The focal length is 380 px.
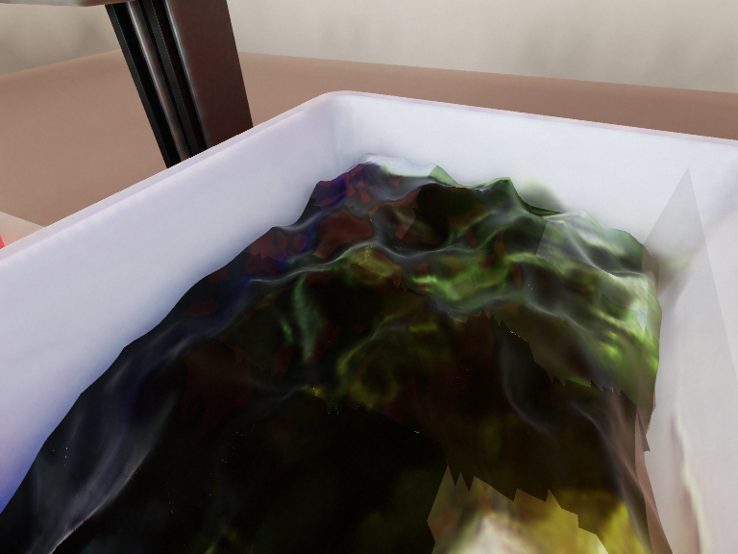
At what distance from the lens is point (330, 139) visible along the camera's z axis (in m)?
0.254

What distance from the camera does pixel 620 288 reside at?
174 mm

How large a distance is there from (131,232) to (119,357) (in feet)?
0.160

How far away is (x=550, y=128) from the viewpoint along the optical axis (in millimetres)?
206

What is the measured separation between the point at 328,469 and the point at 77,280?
11.2 centimetres

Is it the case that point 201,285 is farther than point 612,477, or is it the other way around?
point 201,285

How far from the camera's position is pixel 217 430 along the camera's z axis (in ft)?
0.389

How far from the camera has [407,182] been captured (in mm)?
238

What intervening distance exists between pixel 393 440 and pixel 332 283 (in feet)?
0.235

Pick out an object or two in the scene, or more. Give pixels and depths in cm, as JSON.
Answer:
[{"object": "seaweed", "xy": [412, 382], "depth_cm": 13.2}]

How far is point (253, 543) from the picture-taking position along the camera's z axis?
0.094 m

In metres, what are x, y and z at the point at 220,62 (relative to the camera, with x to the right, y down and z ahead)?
(-0.203, -0.293, 0.526)

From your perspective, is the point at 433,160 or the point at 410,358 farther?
the point at 433,160

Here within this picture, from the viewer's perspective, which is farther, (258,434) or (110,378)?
(110,378)

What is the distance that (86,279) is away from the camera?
0.142 m

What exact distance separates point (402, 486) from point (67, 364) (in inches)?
5.05

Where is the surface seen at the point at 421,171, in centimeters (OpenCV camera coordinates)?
(3.3, -6.7, 24.5)

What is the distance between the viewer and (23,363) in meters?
0.130
